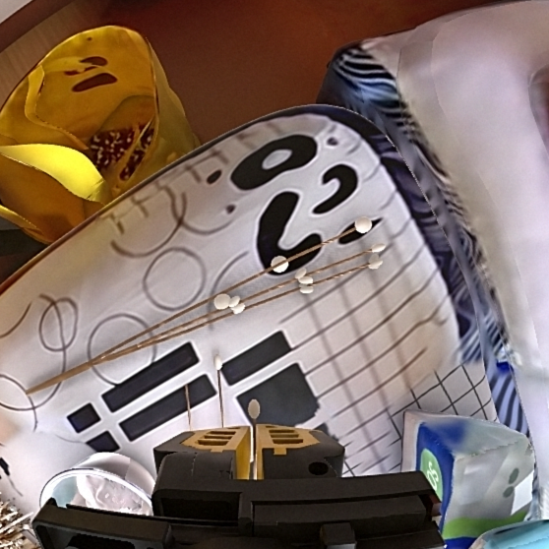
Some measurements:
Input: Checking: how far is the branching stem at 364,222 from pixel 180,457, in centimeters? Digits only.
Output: 14.9
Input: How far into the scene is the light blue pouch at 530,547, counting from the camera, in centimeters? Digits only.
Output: 13.9
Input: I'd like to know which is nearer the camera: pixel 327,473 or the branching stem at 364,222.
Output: pixel 327,473
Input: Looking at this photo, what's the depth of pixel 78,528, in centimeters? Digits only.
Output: 5.9
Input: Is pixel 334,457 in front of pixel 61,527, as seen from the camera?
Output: Nope
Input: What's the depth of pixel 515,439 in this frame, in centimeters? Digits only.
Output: 17.5
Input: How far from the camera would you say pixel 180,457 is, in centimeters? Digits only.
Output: 9.0
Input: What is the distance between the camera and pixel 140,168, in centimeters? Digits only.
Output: 26.5
